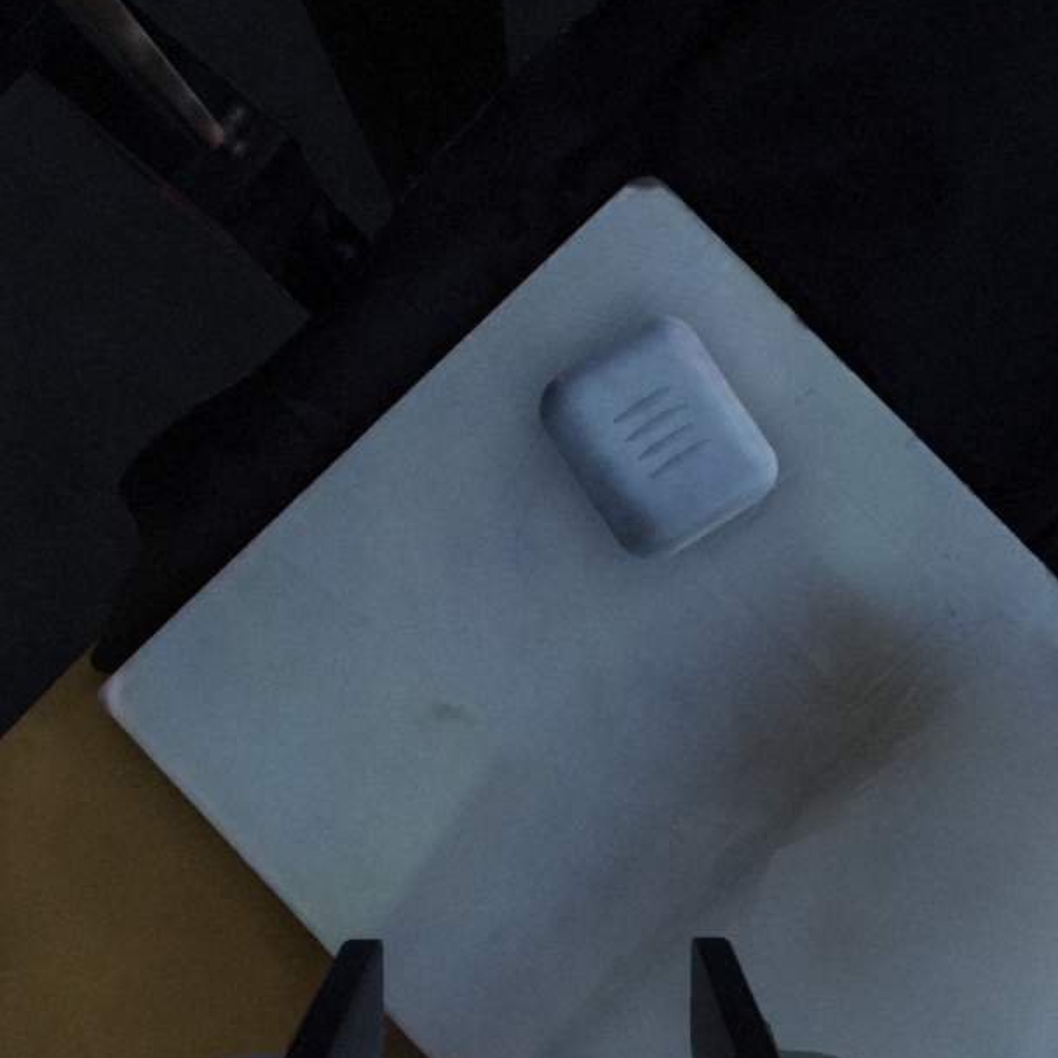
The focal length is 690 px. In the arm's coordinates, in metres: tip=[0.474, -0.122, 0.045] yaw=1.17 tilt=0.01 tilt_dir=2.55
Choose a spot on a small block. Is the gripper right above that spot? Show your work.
Small block: pixel (703, 443)
Spot straight below the gripper: (543, 863)
Error right in the image ≈ 0.036 m
Error up in the image ≈ 0.104 m
Image right, in the arm's axes = (cos(yaw), sin(yaw)) = (cos(1.17), sin(1.17)) = (0.390, 0.921)
Image up, in the arm's axes = (-sin(yaw), cos(yaw)) = (-0.921, 0.390)
Move = error right × image right + error up × image up = 0.036 × (0.390, 0.921) + 0.104 × (-0.921, 0.390) = (-0.082, 0.074) m
New position = tip + move = (0.474, -0.122) + (-0.082, 0.074) = (0.392, -0.048) m
Distance to move = √((-0.082)² + 0.074²) = 0.110 m
Lined up (within 0.02 m)? 0.110 ≥ 0.02, so no
